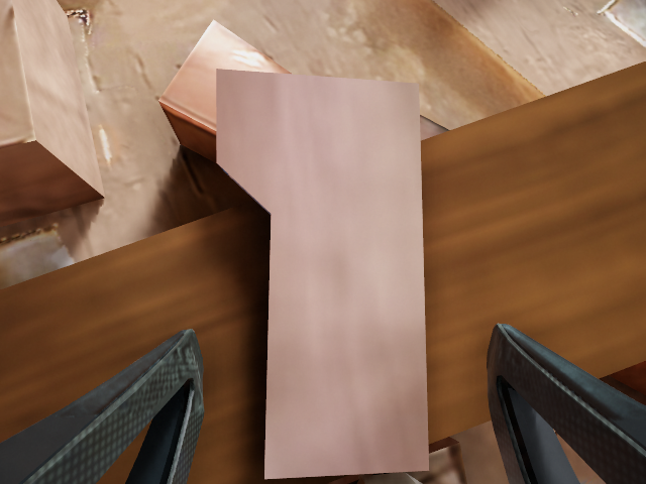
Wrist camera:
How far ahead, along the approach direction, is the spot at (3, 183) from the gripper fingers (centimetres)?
~6.6 centimetres
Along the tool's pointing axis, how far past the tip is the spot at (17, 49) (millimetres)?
~85 millimetres
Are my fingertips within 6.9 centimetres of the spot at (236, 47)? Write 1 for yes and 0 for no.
0
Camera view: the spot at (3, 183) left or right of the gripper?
left
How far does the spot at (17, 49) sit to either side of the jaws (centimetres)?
left by 11.9 centimetres
